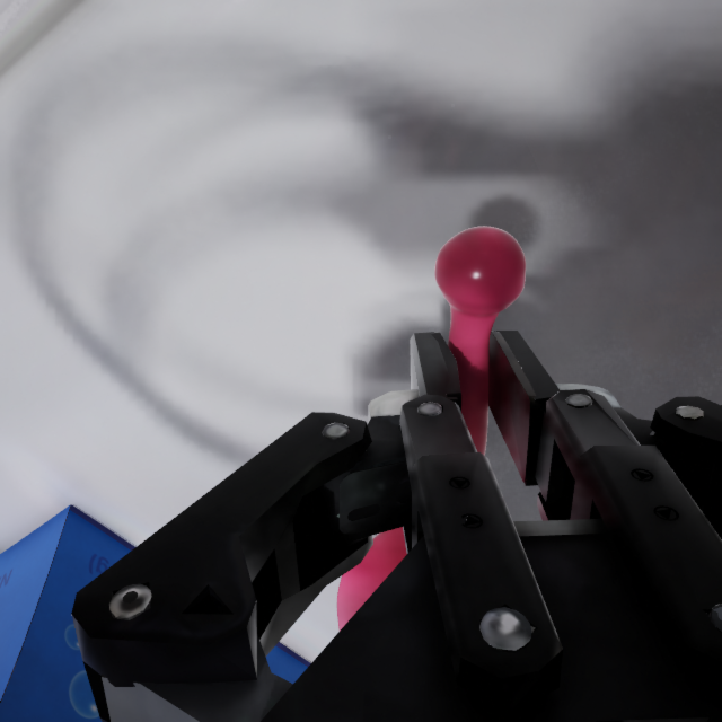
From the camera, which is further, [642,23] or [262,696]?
[642,23]

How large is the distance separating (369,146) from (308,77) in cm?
2.6

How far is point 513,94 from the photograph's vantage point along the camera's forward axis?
0.197 meters

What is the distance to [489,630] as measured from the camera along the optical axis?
0.236ft

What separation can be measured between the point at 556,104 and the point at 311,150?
74 mm

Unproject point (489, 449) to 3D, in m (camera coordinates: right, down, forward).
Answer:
(0.052, 0.036, 0.276)

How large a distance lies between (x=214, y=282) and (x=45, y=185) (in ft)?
0.191

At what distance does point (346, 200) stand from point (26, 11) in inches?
4.32

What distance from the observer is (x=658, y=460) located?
102 millimetres

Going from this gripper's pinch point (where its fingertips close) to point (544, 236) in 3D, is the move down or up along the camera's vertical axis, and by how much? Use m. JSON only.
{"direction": "up", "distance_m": 0.043}

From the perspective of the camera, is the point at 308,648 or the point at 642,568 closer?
the point at 642,568

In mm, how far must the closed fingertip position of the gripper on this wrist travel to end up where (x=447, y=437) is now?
58

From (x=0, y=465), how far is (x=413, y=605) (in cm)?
23.4

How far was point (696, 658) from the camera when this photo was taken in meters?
0.072

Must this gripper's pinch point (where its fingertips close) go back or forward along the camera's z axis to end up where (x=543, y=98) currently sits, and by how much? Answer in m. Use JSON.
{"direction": "forward", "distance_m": 0.026}

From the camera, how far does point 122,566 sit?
0.091 meters

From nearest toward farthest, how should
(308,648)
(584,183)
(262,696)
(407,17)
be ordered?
1. (262,696)
2. (407,17)
3. (584,183)
4. (308,648)

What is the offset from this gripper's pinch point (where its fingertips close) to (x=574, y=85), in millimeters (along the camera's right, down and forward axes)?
(36, -82, 24)

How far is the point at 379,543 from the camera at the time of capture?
0.207 meters

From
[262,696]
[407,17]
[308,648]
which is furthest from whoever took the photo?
[308,648]

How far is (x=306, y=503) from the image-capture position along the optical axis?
12.9 centimetres

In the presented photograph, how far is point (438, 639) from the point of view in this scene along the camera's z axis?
81 millimetres

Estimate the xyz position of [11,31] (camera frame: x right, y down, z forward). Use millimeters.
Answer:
(-105, -99, 202)

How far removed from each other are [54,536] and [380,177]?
7.55 inches

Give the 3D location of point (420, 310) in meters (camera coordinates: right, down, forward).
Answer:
(0.021, -0.018, 0.237)

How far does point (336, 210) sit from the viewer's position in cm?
21.4

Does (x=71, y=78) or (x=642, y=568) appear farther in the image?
(x=71, y=78)
